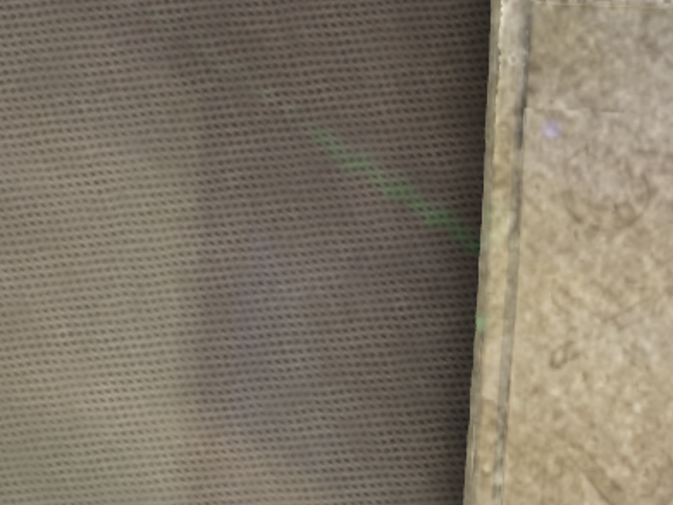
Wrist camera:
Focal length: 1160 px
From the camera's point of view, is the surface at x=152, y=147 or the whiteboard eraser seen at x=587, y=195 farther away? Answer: the surface at x=152, y=147
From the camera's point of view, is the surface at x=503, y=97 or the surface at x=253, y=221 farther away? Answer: the surface at x=253, y=221
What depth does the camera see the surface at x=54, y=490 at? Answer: 24.7 centimeters
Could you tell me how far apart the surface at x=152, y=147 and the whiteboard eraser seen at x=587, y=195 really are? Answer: 9.0 centimeters
